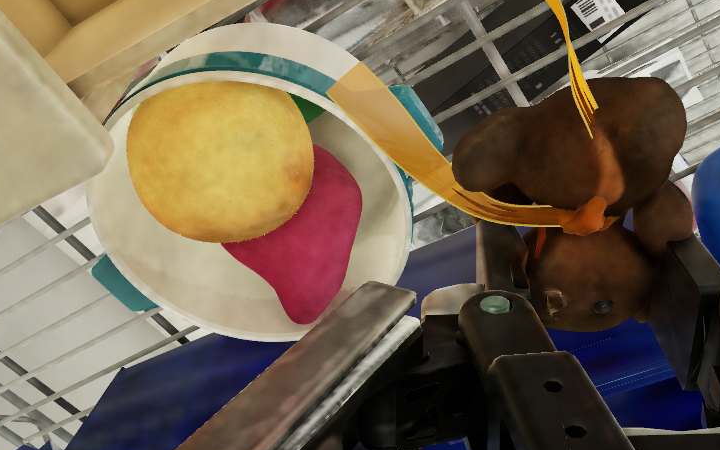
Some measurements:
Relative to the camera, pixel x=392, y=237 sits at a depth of 33.9 cm.
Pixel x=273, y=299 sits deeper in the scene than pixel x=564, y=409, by 26.8 cm.
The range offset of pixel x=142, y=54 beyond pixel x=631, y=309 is 7.1 cm.
